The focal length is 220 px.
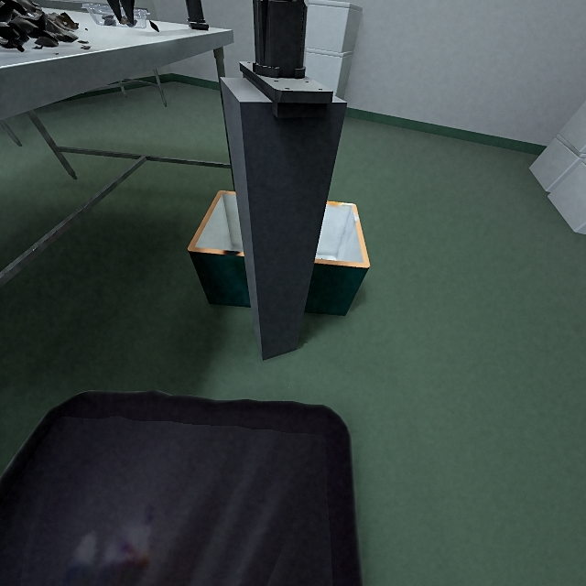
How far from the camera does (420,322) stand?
102.3cm

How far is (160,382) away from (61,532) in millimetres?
578

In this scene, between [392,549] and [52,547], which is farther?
[392,549]

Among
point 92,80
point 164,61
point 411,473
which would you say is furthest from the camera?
point 411,473

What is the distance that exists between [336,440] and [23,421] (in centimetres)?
98.5

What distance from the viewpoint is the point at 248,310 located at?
994 millimetres

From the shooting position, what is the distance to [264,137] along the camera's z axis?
0.282 metres

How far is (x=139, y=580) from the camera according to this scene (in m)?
0.230

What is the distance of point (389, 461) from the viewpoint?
687 millimetres

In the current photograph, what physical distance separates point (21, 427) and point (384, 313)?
4.447ft

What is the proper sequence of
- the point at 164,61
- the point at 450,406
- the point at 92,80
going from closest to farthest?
1. the point at 92,80
2. the point at 164,61
3. the point at 450,406

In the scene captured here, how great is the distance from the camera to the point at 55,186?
1500mm

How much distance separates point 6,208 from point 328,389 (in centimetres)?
210.5

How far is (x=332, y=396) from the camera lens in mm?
795

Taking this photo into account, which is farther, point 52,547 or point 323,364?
point 323,364

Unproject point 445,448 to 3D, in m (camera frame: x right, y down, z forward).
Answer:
(0.502, 0.511, 0.721)

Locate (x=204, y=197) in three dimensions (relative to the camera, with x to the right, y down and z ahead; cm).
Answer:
(-62.7, -67.9, 155.4)

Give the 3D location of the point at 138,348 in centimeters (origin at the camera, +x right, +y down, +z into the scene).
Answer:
(-59.9, 21.5, 85.0)

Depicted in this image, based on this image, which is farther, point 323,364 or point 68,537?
point 323,364

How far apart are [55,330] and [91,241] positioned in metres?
0.566

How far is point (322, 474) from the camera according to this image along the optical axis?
0.304 metres

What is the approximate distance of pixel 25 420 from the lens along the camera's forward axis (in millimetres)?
683

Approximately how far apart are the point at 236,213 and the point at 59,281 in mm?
878
